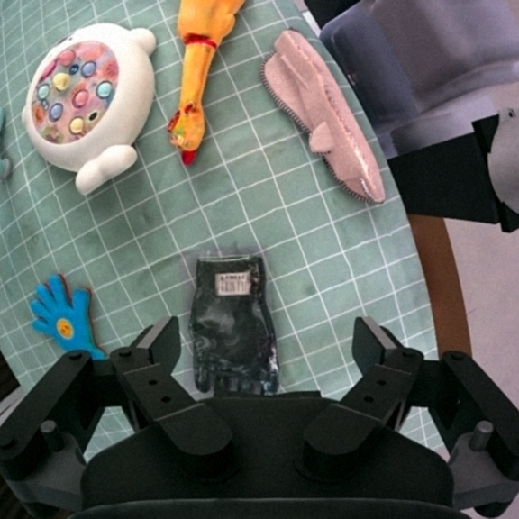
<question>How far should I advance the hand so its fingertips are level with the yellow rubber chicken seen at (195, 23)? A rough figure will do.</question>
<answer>18 centimetres</answer>
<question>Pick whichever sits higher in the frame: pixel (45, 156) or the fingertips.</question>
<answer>pixel (45, 156)</answer>
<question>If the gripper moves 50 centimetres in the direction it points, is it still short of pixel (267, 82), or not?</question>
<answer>no</answer>
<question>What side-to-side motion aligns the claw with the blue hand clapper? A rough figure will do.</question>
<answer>left: 29 centimetres</answer>
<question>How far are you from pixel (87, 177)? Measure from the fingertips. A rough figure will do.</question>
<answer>29 centimetres</answer>
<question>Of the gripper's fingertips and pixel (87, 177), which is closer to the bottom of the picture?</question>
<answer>the gripper's fingertips</answer>
